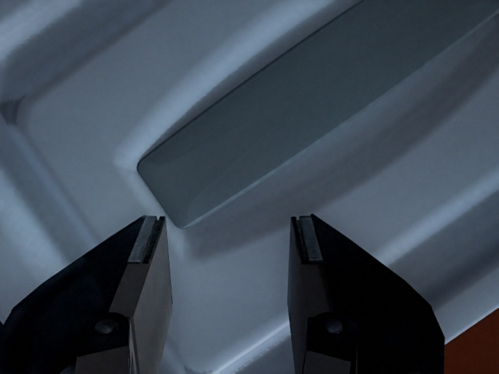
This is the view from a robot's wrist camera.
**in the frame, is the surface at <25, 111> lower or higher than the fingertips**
higher

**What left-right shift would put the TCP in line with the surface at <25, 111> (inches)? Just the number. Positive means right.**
-2.5

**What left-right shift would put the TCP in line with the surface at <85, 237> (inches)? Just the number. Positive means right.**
-1.8

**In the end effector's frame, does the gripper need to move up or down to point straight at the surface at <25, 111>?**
up

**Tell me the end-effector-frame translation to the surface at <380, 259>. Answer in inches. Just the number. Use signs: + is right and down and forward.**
(1.8, 0.5, 0.9)

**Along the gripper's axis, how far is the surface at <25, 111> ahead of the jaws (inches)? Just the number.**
1.6

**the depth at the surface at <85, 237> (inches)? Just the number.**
6.0

